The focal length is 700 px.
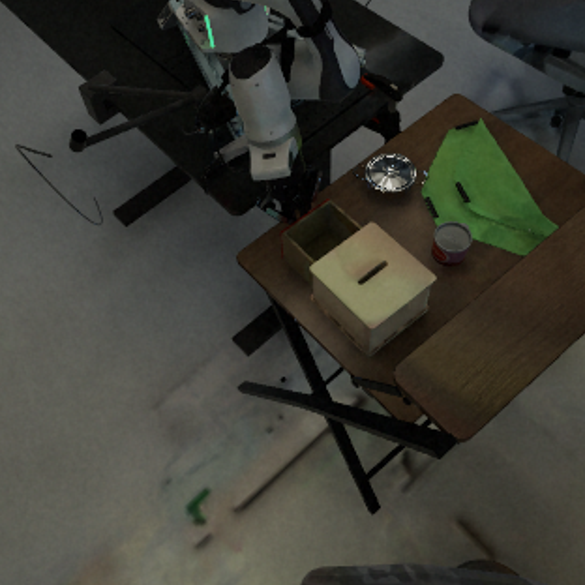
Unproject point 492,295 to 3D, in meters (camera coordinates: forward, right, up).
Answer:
(1.144, 0.313, -0.003)

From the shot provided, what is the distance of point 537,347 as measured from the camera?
1098mm

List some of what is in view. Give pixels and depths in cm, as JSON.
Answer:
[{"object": "green cloth", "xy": [458, 180], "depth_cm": 141.3}, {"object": "wooden box", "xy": [387, 295], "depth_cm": 117.3}, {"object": "silver lid", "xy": [394, 169], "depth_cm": 138.2}]

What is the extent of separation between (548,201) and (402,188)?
279 mm

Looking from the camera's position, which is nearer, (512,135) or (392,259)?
(392,259)

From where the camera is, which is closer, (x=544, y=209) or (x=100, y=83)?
(x=544, y=209)

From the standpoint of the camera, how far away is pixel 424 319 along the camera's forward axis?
126.9 centimetres

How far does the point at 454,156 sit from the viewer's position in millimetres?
1448

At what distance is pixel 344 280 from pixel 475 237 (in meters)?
0.313

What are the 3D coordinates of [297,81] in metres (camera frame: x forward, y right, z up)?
(1.120, 0.008, 0.340)

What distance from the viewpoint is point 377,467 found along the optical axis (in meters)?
1.750

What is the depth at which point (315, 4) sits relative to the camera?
1.021 m

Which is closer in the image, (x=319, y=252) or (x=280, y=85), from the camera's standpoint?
(x=280, y=85)

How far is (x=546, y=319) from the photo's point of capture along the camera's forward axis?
112.0cm

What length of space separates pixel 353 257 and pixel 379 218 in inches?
7.89

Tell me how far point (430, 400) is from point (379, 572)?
27.0cm

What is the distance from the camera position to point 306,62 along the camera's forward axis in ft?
3.616

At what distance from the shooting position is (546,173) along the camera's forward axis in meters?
1.422
